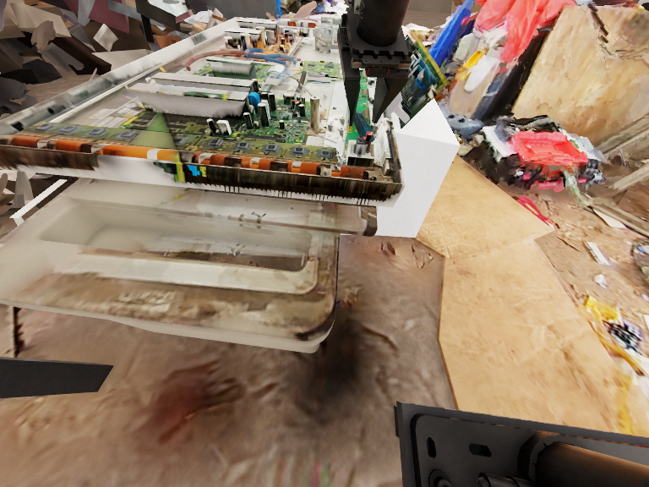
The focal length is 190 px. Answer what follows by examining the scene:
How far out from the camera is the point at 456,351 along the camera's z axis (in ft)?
1.371

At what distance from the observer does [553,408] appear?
0.368 metres

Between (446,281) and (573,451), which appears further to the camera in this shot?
(446,281)

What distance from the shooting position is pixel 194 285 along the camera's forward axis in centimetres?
20.8

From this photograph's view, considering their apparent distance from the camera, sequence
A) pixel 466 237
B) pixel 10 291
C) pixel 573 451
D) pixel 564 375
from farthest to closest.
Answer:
pixel 466 237 > pixel 564 375 > pixel 10 291 > pixel 573 451

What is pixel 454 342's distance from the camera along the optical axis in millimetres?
428

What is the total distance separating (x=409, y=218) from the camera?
0.519 meters

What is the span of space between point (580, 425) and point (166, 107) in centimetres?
94.3

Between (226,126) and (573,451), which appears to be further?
(226,126)

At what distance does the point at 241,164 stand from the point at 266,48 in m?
0.597

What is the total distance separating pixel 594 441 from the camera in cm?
14.2

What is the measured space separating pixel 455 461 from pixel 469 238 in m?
0.619

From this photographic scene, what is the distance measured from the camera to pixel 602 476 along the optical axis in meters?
0.102

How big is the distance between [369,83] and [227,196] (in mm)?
466

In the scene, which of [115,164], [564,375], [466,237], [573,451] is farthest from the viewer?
[466,237]

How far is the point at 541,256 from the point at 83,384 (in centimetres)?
112.1

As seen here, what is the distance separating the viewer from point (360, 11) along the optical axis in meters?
0.233

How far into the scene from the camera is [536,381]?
0.392 meters

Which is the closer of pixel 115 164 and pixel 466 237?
pixel 115 164

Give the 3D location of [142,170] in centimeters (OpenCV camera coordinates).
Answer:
(-24.6, -9.9, 26.0)

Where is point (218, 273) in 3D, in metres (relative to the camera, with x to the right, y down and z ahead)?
(-0.120, 0.034, 0.217)

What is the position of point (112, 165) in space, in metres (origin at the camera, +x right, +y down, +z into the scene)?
(-0.283, -0.105, 0.257)

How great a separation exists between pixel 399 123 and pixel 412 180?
11.8 centimetres
